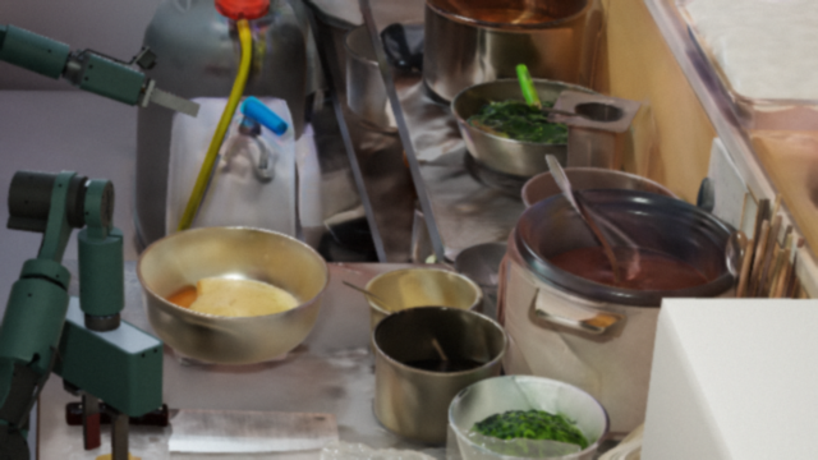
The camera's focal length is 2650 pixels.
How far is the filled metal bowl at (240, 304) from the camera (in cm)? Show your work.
Real size ≈ 20.4 cm
Opposite edges: (142, 294), (323, 294)
Size in pixels = 323 - 142 = 181 px
Distance = focal length * real size / size in pixels = 2650 * 20.4 / 181 = 298.7 cm
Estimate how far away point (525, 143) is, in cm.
350.6
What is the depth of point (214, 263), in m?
3.128
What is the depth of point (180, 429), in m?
2.885
